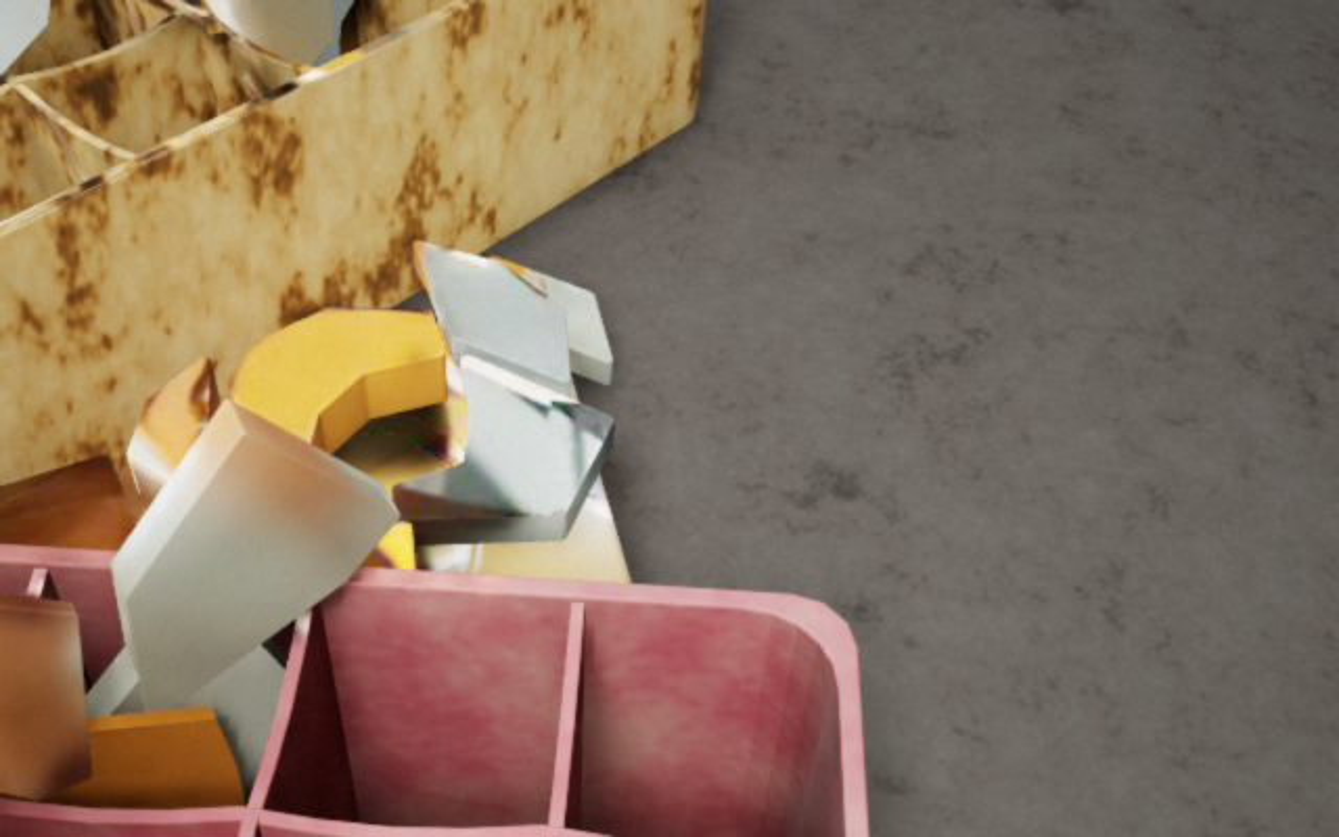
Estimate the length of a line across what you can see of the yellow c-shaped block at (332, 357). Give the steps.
True span: about 4.1 cm
Endpoints: (313, 316), (363, 425)
Apparent span = sqrt((363 - 313)^2 + (425 - 316)^2) = 120 px
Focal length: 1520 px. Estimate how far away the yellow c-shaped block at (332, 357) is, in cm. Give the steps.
Distance = focal length * true span / apparent span = 1520 * 4.1 / 120 = 51.9 cm
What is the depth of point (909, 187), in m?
0.701
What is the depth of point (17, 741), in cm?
32.9
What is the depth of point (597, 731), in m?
0.415
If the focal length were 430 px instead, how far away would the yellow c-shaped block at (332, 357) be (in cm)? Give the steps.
Distance = focal length * true span / apparent span = 430 * 4.1 / 120 = 14.7 cm
